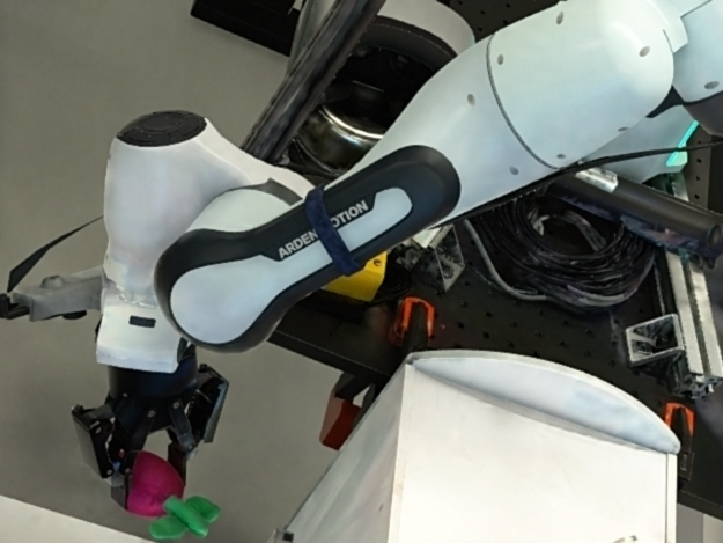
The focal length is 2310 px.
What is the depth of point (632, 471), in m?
1.95
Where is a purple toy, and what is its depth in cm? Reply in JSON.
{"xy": [159, 478], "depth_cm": 196.7}
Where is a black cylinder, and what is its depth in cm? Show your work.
Position in the image: (605, 196)
Opposite edges: (625, 231), (644, 185)
Apparent size = √((644 - 625)² + (231 - 185)²) = 50 px
Physical size ≈ 4.7 cm
Depth = focal length · physical size / apparent size = 2310 · 4.7 / 50 = 217.1 cm
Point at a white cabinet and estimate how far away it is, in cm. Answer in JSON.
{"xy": [577, 388], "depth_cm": 191.1}
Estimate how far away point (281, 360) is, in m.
2.92
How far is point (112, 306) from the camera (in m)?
1.83
